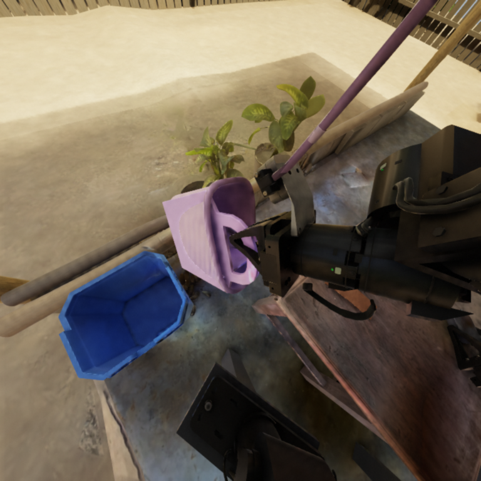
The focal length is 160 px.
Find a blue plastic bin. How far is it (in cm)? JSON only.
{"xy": [117, 327], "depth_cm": 65.6}
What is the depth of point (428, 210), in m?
0.07
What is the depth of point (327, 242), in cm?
14.1
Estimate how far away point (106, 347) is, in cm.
54.8
